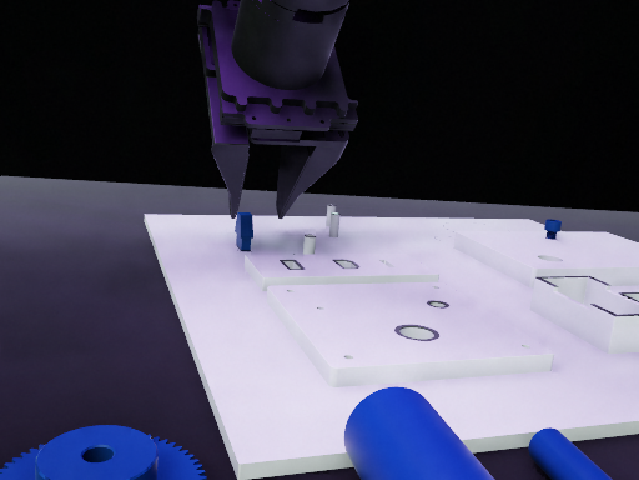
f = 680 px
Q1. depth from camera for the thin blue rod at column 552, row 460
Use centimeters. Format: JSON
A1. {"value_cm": 23}

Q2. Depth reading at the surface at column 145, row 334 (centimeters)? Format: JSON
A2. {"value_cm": 34}

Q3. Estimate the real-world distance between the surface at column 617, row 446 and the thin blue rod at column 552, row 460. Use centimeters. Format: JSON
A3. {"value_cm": 5}

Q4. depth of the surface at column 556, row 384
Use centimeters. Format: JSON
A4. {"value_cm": 30}

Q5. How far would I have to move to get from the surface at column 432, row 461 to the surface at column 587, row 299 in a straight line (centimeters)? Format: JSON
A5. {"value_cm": 26}

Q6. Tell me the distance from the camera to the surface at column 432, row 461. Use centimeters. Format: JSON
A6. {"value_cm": 18}

